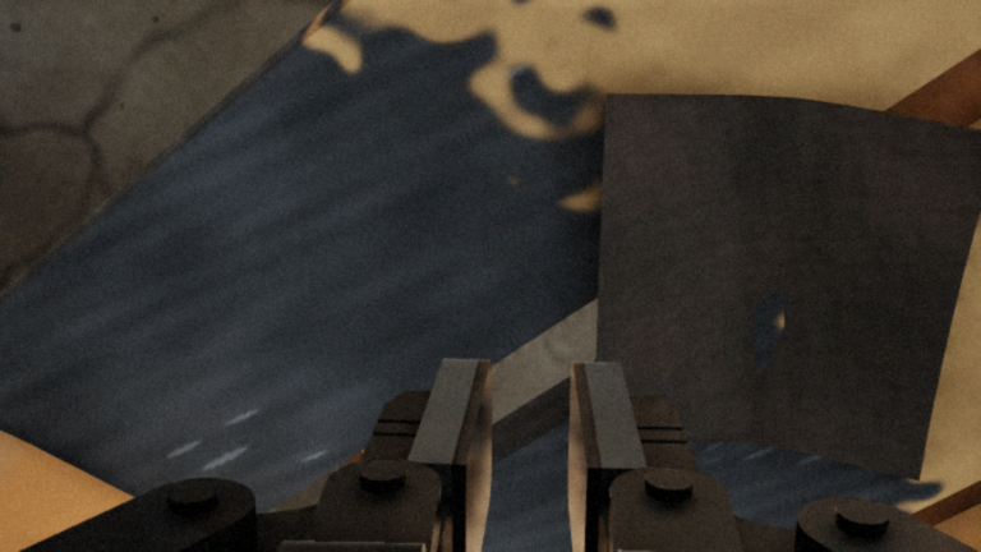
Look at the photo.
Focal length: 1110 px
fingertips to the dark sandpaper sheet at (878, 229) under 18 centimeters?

yes

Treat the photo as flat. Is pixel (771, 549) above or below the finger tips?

below

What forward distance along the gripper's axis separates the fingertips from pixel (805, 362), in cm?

10.7 centimeters

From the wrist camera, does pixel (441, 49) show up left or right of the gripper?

left

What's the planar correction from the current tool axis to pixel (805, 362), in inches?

2.5 inches to the right; 1.0 inches down

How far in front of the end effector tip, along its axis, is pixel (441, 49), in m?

0.089 meters

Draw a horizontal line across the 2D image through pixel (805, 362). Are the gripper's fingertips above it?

no

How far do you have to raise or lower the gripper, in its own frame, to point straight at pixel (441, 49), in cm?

4.7 centimeters up

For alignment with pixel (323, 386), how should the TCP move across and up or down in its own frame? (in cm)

5.3 centimeters to the left; 3.7 centimeters down

